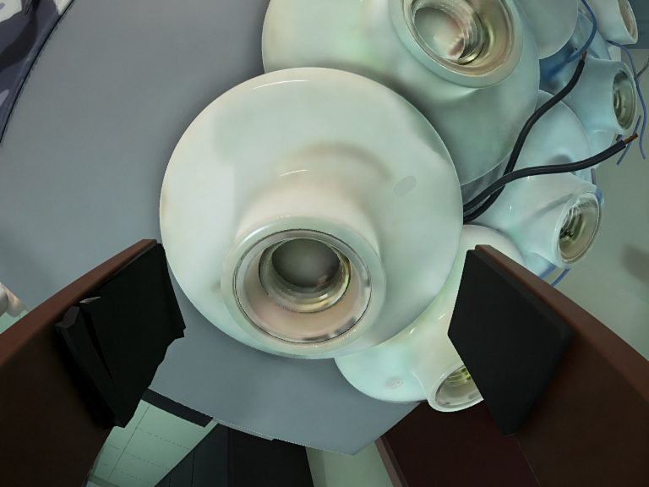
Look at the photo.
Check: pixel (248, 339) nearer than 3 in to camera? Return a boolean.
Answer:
False
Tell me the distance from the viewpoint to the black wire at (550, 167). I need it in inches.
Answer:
3.7 in, roughly.
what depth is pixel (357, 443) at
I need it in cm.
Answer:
22.0 cm or so.
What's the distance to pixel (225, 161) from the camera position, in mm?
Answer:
Looks like 102 mm.
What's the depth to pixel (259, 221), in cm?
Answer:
Its depth is about 7.7 cm.
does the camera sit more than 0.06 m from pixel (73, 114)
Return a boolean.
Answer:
True
